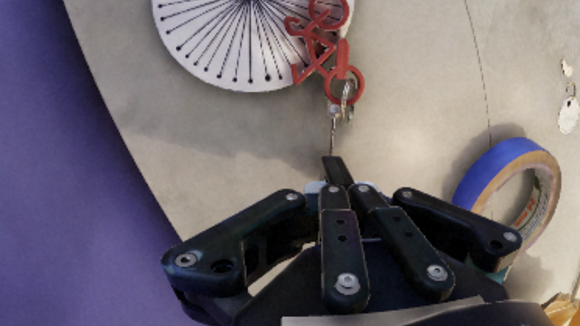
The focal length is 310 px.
<question>What forward distance along the approach axis separates the fingertips from the white key tag at (569, 109), in inches?</question>
<answer>0.2 in</answer>
<question>State the up/down offset of the white key tag at (569, 109) from the gripper's pointing line in the gripper frame. Give it in inches.</question>
<answer>1.7 in up</answer>
<question>lateral offset of the white key tag at (569, 109) from the gripper fingers, in inches?</question>
<answer>8.1 in to the right</answer>
